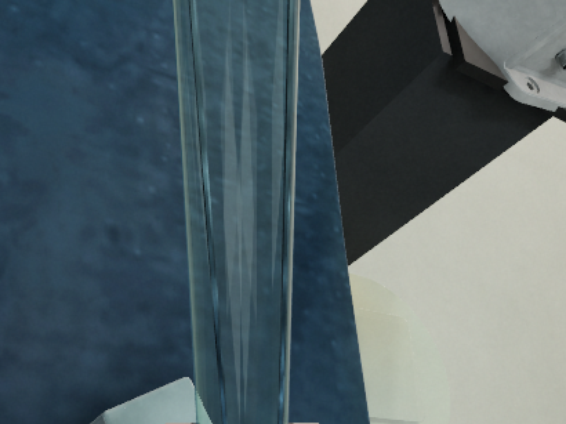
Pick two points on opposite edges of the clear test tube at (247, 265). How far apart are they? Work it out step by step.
Real size ~ 1.6 cm
Opposite edges: (187, 265), (292, 265)
Size in pixels = 292 - 187 = 105 px
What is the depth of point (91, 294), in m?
0.274
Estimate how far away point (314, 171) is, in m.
0.378
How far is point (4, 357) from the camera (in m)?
0.245
